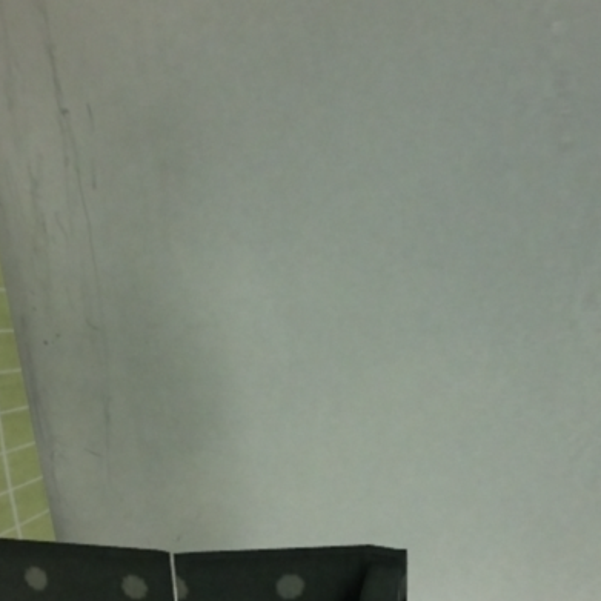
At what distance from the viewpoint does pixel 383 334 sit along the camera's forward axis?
319mm

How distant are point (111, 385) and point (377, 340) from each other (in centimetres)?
32.5

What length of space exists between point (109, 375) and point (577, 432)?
0.532m

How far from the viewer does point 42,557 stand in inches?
4.40

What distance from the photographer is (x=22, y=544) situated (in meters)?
0.116

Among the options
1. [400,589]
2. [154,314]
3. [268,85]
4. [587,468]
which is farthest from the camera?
[154,314]

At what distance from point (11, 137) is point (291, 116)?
311mm

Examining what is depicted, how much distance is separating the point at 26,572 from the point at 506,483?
0.361 meters

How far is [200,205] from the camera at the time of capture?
1.298 ft

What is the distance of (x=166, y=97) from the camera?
0.411m

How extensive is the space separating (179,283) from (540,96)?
398 millimetres

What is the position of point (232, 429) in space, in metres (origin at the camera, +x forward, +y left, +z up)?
(0.374, 0.070, -0.161)

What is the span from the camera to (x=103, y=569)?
104 mm

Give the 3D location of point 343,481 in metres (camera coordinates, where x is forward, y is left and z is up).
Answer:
(0.324, -0.053, -0.215)

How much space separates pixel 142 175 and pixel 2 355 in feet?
0.886

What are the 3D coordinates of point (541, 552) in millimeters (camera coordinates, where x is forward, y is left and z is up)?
(240, -266, -280)

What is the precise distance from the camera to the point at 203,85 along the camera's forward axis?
39.7cm

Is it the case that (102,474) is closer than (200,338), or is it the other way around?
(200,338)

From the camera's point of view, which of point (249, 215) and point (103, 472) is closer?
point (249, 215)

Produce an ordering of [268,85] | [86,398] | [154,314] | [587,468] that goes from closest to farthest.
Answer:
[587,468], [268,85], [154,314], [86,398]

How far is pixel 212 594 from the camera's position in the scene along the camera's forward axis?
0.091 meters

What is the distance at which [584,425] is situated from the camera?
239 mm

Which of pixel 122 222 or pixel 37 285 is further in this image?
pixel 37 285
